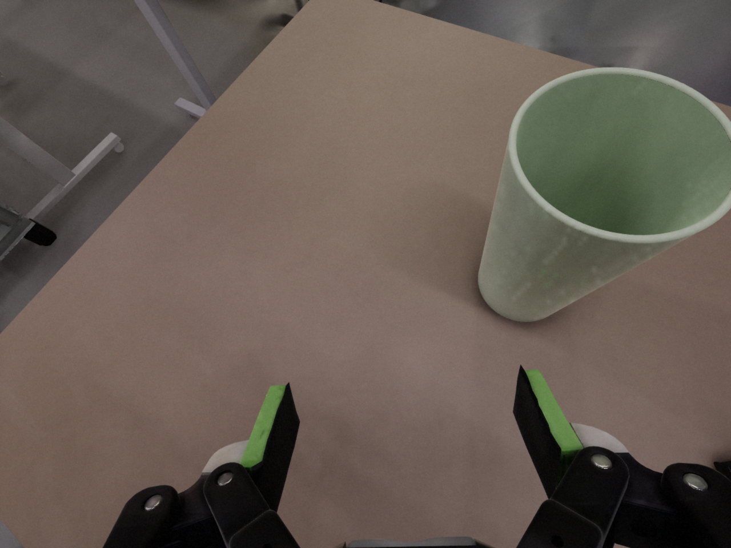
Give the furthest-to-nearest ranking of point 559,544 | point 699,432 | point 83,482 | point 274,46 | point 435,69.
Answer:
1. point 274,46
2. point 435,69
3. point 83,482
4. point 699,432
5. point 559,544

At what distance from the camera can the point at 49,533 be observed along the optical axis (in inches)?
10.73

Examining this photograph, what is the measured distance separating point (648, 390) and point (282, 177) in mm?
343

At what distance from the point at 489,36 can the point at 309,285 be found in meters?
0.33

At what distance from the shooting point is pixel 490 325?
0.953ft

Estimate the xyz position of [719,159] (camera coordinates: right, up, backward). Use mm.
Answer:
(145, 47, -154)

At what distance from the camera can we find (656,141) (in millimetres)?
182

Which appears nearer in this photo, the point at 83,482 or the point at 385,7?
the point at 83,482

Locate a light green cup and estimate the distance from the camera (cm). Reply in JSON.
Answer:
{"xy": [569, 220], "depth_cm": 14.4}

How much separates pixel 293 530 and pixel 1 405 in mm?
268

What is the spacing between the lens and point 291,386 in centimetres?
29.1

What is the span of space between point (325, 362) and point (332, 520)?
0.345 ft

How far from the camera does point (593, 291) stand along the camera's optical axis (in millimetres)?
291

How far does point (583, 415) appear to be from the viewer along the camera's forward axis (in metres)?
0.26

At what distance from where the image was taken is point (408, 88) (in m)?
0.39

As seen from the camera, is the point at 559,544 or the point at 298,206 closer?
the point at 559,544

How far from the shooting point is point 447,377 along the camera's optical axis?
28.0 centimetres

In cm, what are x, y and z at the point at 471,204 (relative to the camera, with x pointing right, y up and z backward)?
(9.3, 6.1, -33.2)
